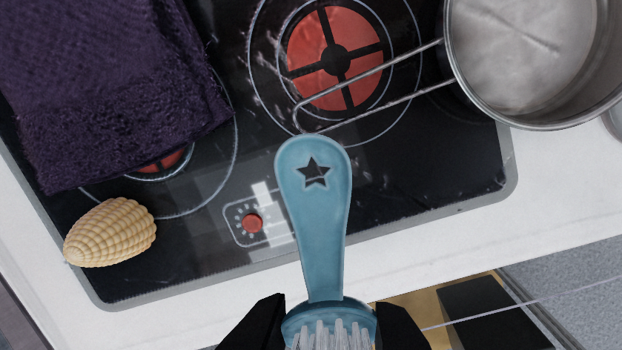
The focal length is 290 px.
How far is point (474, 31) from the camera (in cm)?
15.1
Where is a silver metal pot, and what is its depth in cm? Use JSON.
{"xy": [574, 38], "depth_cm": 15.3}
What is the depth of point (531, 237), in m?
0.186
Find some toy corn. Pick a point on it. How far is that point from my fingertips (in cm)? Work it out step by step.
Where the fingertips would meet: at (331, 320), depth ≈ 12.6 cm
Toy corn: at (87, 242), depth ≈ 14.4 cm
Ahead = object depth - fingertip depth = 14.4 - 12.6 = 1.8 cm
Right of the fingertips ≈ -12.1 cm
Down from the fingertips ≈ -3.0 cm
Distance = √(ahead² + right² + down²) = √(1.8² + (-12.1)² + (-3.0)²) = 12.6 cm
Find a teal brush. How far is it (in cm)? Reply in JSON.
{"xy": [351, 324], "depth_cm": 11.5}
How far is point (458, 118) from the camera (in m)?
0.163
